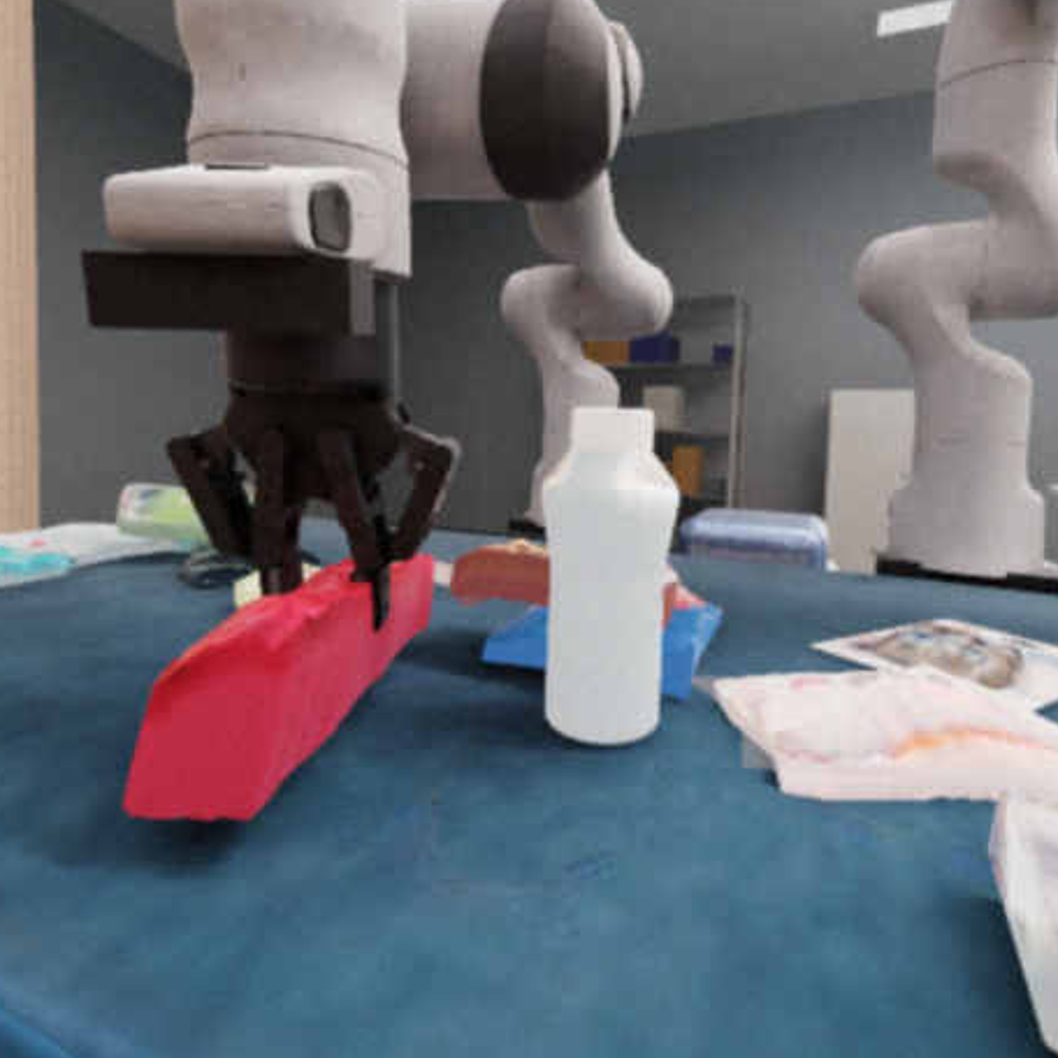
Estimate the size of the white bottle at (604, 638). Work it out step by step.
Physical span ~ 13.9 cm
Edges: (601, 744), (611, 450)
Span in pixels = sqrt((611 - 601)**2 + (744 - 450)**2) = 294 px
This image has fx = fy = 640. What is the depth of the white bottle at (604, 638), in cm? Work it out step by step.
Depth = focal length * physical span / span in pixels = 640 * 13.9 / 294 = 30.3 cm
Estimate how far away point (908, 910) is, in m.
0.204
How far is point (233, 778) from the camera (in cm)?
21.4
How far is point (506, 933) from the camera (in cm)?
18.9
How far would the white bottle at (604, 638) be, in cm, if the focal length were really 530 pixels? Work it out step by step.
Depth = focal length * physical span / span in pixels = 530 * 13.9 / 294 = 25.1 cm
